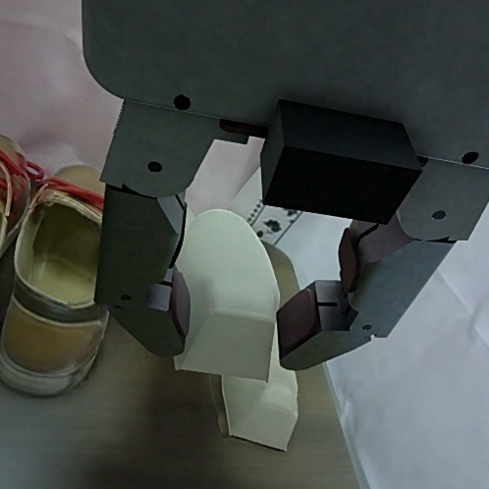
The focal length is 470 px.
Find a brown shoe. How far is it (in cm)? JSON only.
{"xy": [60, 244], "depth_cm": 45.8}
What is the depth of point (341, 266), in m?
0.23
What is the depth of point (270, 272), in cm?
30.6
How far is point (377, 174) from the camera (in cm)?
13.0
